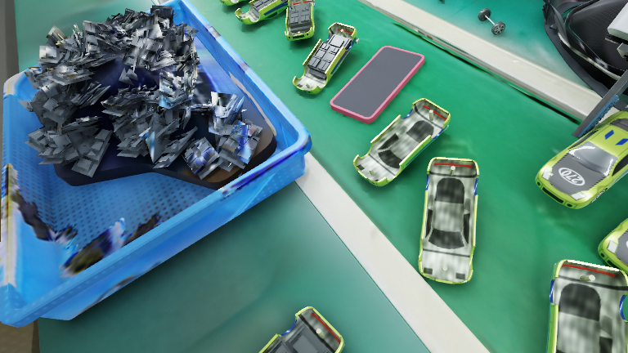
Of the wheel axle at <499, 26> and the green car shell at <448, 211>, the more distant from the viewpoint is the wheel axle.
As far as I can tell, the phone at <379, 81> is 22.4 inches from the camera.
The overall length of the green car shell at <448, 211> works out to 5.5 inches.
